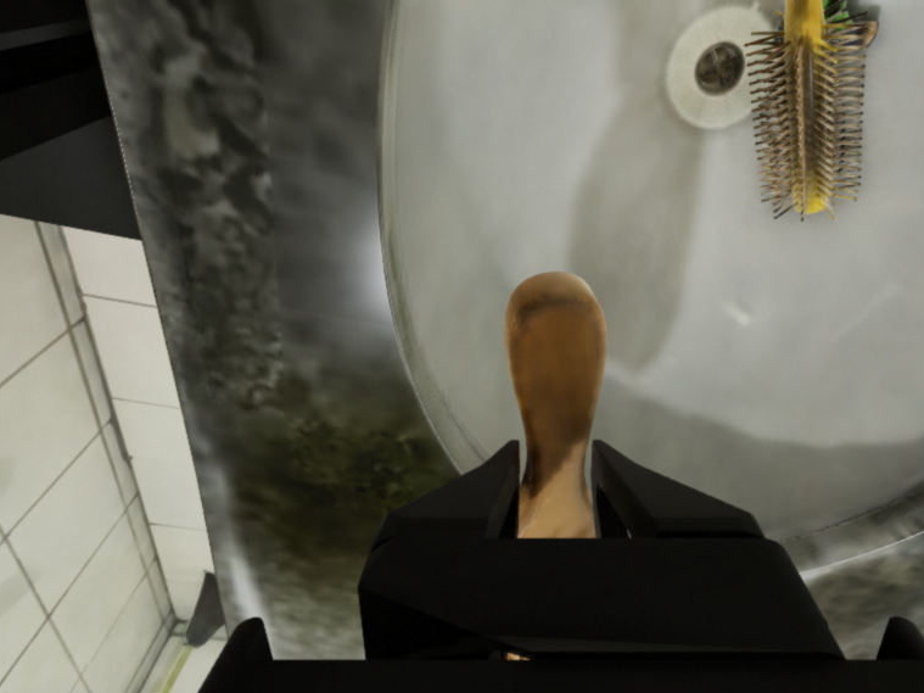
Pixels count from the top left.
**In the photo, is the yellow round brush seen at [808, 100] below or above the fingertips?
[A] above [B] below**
A

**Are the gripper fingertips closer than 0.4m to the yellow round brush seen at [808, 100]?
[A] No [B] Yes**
B

